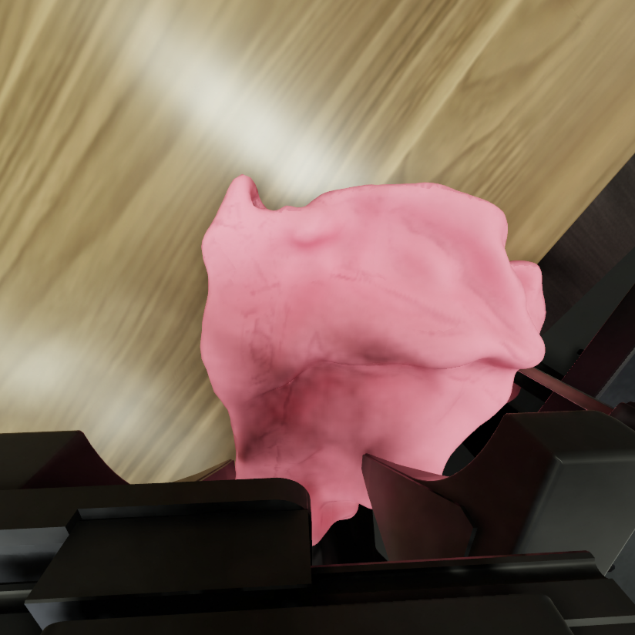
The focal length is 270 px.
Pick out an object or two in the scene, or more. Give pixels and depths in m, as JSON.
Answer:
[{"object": "pink shirt", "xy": [382, 344], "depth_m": 0.115}]

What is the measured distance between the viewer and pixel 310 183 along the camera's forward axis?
0.145m

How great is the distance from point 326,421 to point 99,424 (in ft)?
0.488

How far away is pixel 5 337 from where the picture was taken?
0.147 meters

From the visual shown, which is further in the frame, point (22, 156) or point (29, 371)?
point (29, 371)

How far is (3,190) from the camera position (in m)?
0.127

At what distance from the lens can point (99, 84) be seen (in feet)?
0.394

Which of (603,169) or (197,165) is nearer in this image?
(197,165)

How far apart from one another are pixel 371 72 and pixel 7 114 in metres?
0.180

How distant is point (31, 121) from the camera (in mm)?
120

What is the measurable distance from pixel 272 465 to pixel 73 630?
5.40 inches

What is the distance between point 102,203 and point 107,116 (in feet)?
0.137

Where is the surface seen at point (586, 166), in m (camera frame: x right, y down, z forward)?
(0.152, -0.087, 0.162)

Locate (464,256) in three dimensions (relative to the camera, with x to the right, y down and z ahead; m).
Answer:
(0.063, -0.028, 0.123)

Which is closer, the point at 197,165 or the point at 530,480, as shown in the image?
the point at 530,480

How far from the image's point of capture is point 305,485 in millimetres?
173

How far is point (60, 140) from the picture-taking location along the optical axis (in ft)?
0.408

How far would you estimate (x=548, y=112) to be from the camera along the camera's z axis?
0.151 m
